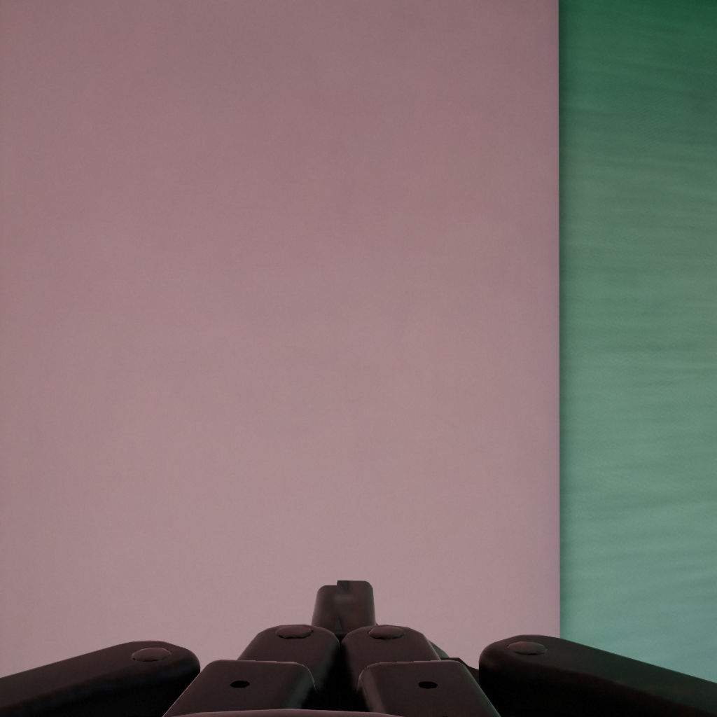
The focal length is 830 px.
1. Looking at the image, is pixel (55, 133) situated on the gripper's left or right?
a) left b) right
a
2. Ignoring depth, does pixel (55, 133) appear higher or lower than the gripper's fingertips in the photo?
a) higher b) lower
a
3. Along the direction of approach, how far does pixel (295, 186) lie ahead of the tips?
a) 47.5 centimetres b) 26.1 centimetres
b
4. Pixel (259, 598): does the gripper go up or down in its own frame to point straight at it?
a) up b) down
b
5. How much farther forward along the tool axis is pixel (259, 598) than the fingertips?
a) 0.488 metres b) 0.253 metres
b
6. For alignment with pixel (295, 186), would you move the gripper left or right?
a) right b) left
b
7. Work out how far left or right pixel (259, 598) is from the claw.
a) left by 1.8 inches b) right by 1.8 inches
a
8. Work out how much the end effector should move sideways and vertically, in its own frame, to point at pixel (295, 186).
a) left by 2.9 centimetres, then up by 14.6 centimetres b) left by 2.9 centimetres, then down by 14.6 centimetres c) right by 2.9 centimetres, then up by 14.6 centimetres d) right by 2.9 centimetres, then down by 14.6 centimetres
a
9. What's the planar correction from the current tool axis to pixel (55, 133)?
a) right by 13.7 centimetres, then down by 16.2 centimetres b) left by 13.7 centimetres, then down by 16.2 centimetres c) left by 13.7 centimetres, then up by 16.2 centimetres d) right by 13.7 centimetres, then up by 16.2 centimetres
c
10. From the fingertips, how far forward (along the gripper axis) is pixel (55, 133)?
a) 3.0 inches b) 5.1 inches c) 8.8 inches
c
